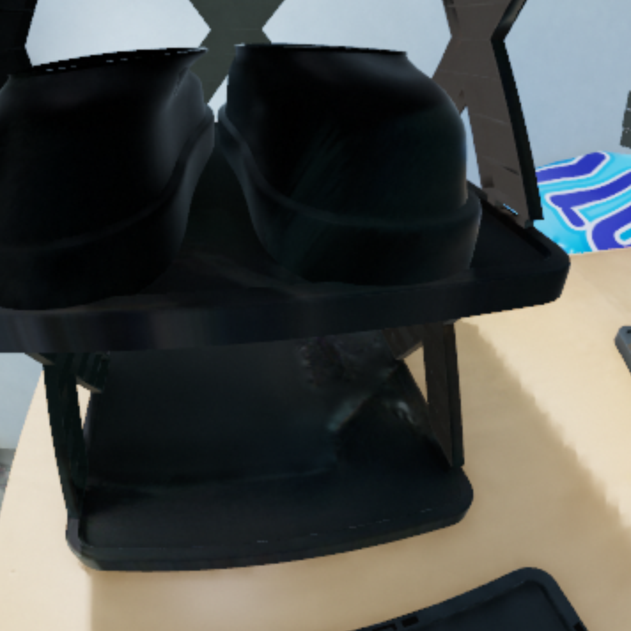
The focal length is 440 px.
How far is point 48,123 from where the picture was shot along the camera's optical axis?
0.331 feet

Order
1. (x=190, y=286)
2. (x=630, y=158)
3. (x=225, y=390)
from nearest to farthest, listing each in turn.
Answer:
(x=190, y=286) < (x=225, y=390) < (x=630, y=158)

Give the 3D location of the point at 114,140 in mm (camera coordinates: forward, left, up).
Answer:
(113, 60, 49)

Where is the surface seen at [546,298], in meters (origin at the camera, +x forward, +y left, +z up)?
(0.150, -0.086, 0.004)

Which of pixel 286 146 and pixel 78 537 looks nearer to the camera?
pixel 286 146

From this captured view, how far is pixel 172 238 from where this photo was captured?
0.146m

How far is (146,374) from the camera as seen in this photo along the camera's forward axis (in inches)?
13.15

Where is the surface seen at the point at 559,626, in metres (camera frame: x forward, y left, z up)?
(0.178, -0.126, -0.178)

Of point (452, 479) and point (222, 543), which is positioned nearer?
point (222, 543)

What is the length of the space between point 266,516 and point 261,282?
16.8cm

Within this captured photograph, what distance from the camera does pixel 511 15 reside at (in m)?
0.152

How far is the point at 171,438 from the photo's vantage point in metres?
0.287

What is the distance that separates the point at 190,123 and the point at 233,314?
141 millimetres

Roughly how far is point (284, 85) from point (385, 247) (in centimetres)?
5.9

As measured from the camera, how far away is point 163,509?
24.3 cm

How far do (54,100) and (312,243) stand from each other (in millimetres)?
91

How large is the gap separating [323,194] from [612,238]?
2.185ft

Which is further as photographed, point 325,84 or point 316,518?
point 316,518

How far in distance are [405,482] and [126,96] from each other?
25.6 centimetres

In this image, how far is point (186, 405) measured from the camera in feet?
1.028

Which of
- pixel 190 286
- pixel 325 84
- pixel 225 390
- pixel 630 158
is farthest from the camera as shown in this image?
pixel 630 158

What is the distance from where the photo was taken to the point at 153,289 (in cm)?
13.5

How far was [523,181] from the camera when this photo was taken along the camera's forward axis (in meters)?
0.168
